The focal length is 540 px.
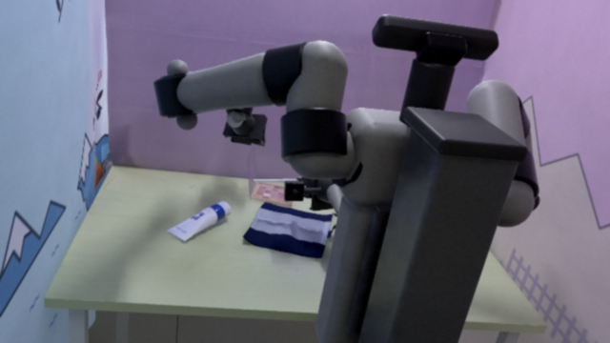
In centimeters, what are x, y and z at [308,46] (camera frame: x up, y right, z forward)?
(17.8, 0.5, 76.7)

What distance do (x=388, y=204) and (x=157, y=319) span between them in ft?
5.02

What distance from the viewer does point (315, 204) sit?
1.23 m

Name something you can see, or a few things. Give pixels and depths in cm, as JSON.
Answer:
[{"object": "pink eyeshadow palette", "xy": [262, 193], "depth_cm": 148.8}]

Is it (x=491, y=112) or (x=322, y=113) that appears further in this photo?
(x=491, y=112)

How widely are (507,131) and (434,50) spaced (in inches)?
7.81

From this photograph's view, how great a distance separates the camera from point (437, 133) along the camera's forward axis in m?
0.62

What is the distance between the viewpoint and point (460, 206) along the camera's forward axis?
0.64 m

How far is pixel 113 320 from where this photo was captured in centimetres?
201.7

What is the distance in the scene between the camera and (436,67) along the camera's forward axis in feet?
2.40

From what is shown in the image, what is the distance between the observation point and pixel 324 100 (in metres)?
0.75

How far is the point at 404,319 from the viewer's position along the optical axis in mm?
698

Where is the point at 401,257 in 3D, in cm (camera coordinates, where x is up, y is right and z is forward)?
(-11.0, 12.3, 69.1)

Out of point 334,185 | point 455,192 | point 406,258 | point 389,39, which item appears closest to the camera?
point 455,192

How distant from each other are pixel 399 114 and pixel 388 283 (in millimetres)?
253

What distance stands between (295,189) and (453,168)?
0.58 m

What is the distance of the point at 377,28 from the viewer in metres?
0.73

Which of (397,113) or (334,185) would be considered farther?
(334,185)
